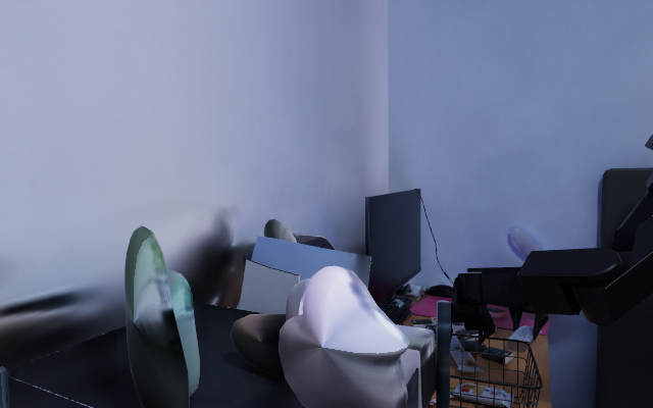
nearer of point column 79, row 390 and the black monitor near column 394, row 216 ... point column 79, row 390
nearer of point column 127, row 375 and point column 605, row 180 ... point column 127, row 375
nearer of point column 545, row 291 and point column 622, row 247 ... point column 545, row 291
